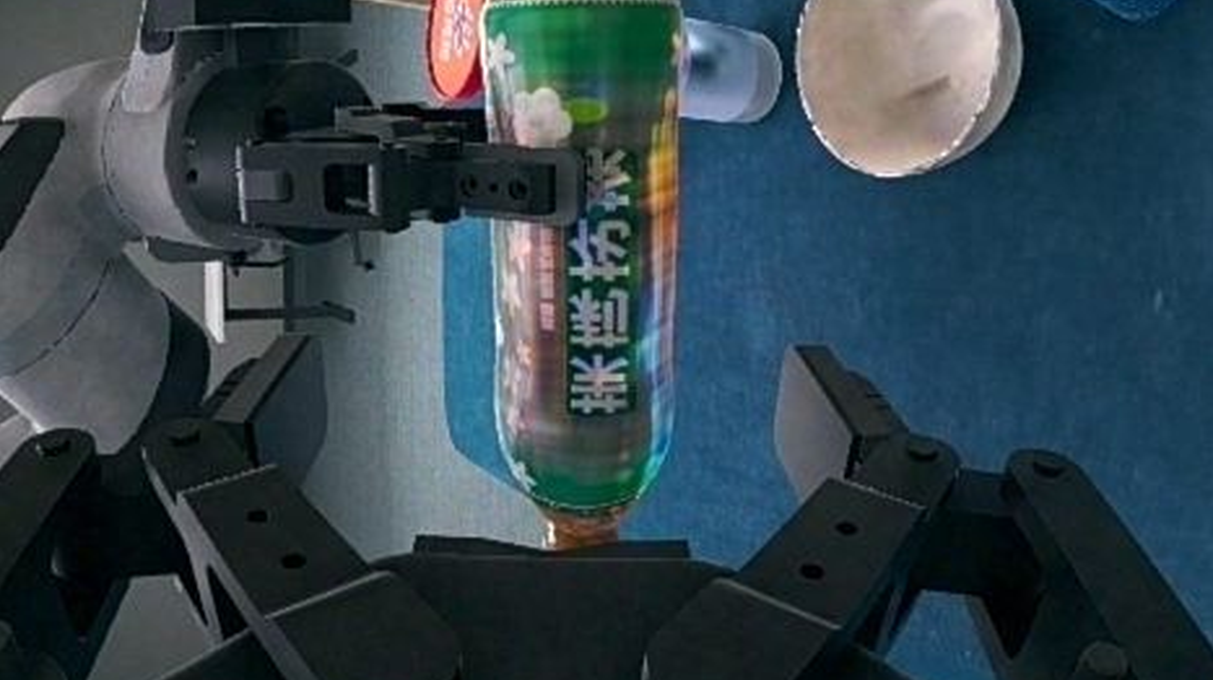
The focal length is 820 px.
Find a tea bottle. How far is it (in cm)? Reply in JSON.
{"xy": [583, 286], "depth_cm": 24.4}
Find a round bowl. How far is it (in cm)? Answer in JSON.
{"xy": [912, 68], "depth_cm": 37.2}
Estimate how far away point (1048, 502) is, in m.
0.09
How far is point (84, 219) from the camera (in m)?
0.33
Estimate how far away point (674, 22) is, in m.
0.23
